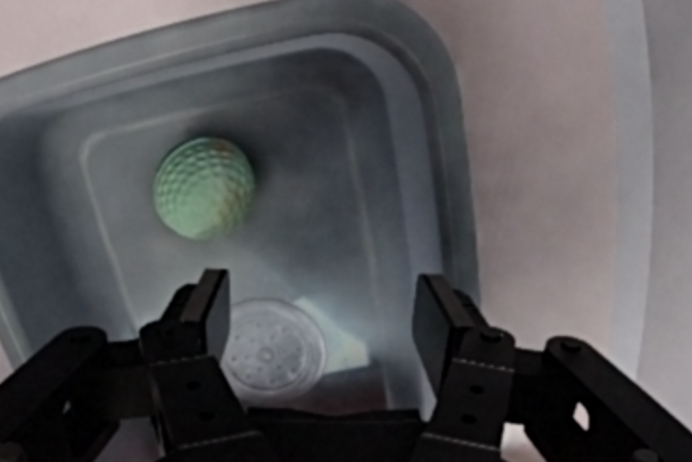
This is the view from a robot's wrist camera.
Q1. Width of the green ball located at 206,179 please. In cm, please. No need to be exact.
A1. 4

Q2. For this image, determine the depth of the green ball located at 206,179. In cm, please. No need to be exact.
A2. 19

